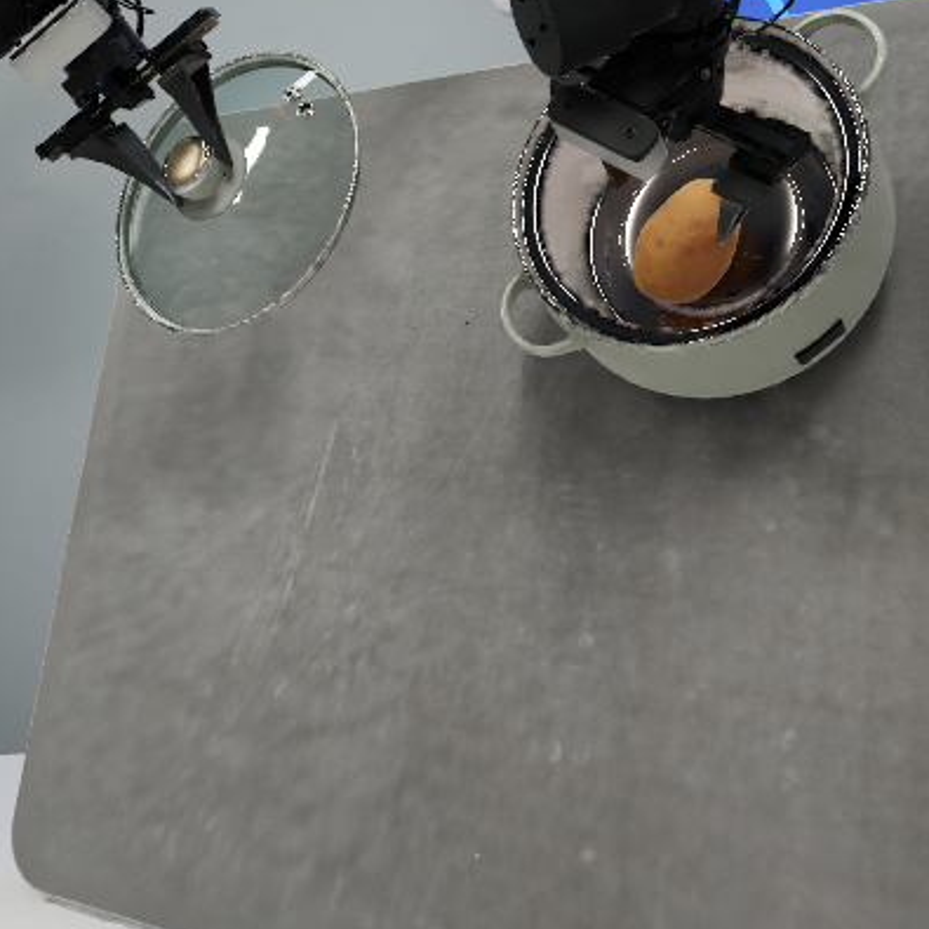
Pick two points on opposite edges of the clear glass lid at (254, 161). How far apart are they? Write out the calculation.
Physical span ≈ 23.4 cm
Opposite edges: (171, 329), (307, 56)
Span in pixels = √((307 − 171)² + (329 − 56)²) = 305 px
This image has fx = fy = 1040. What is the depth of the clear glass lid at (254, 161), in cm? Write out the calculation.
Distance from the camera = focal length × physical span ÷ span in pixels = 1040 × 23.4 ÷ 305 = 79.8 cm
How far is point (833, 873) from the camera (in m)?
0.66
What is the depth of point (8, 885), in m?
0.98
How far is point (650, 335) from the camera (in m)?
0.67
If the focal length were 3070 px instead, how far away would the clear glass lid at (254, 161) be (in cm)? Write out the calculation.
Distance from the camera = focal length × physical span ÷ span in pixels = 3070 × 23.4 ÷ 305 = 235.5 cm
